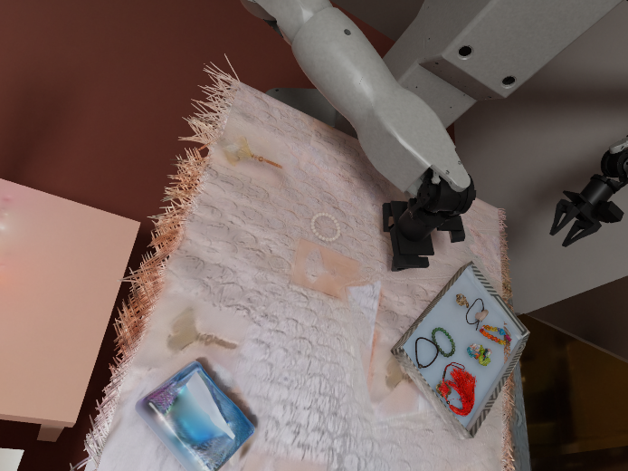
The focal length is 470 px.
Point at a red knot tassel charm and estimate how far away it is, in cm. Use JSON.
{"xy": [469, 382], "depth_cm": 97.6}
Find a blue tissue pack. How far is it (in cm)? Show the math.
Pixel: (204, 431)
Endpoints: (162, 381), (229, 459)
Size in the image = √((229 - 162)² + (459 - 381)²) = 103 px
Physical size ≈ 13.4 cm
Distance from the camera = focal length · physical size / size in the image = 470 · 13.4 / 103 = 61.1 cm
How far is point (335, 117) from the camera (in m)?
1.49
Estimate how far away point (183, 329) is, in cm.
71.1
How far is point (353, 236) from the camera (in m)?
0.97
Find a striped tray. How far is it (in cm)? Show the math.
Pixel: (443, 308)
Endpoints: (428, 305), (499, 392)
Size in the image = √((499 - 428)² + (392 - 305)²) = 112 px
Physical size ≈ 24.0 cm
Distance from the camera = focal length · physical size / size in the image = 470 · 24.0 / 112 = 100.7 cm
